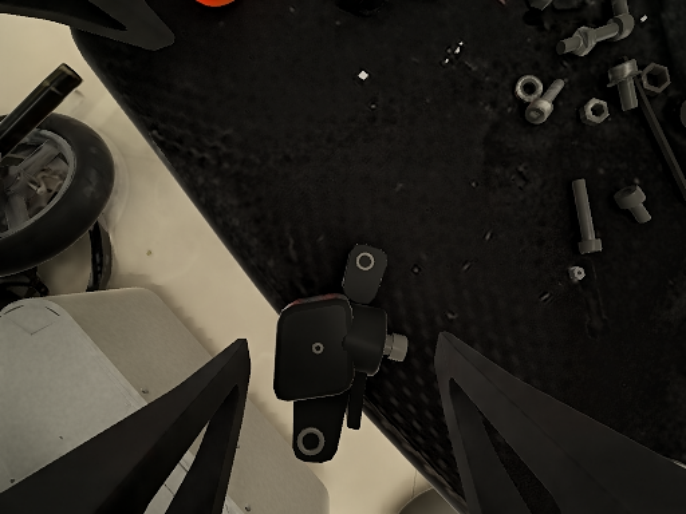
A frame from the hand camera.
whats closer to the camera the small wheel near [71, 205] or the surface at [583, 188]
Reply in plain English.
The surface at [583, 188] is the nearer one.
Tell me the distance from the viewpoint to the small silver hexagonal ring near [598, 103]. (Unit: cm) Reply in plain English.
Its depth is about 15.1cm.
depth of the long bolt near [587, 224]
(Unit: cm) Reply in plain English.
I'd estimate 14.8cm.
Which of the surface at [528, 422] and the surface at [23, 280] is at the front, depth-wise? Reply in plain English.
Going with the surface at [528, 422].
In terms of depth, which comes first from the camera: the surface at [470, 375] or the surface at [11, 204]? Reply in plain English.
Should be the surface at [470, 375].
